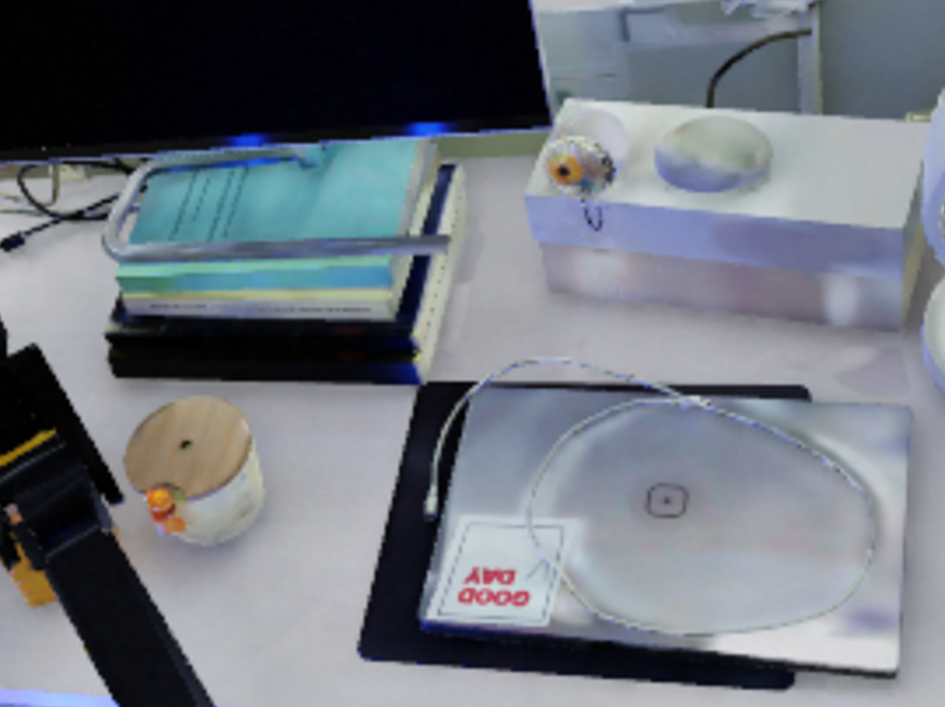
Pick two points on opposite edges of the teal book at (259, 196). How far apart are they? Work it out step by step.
Physical size: about 25.6 cm
Edges: (140, 205), (416, 186)
Size in the image = sqrt((416 - 140)^2 + (205 - 186)^2) = 277 px
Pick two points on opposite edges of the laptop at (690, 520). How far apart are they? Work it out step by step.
Physical size: about 23.8 cm
Edges: (536, 494), (867, 550)
Size in the image = sqrt((867 - 536)^2 + (550 - 494)^2) = 336 px
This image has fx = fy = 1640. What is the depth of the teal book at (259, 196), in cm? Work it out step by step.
Depth = focal length * physical size / size in the image = 1640 * 25.6 / 277 = 151.6 cm
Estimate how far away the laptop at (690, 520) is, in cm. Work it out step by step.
Depth = focal length * physical size / size in the image = 1640 * 23.8 / 336 = 116.2 cm
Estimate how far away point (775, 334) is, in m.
1.315
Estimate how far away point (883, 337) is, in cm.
128.3
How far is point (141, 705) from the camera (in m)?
0.996
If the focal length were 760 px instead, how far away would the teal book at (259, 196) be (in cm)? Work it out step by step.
Depth = focal length * physical size / size in the image = 760 * 25.6 / 277 = 70.2 cm
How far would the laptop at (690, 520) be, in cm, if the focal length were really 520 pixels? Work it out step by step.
Depth = focal length * physical size / size in the image = 520 * 23.8 / 336 = 36.8 cm
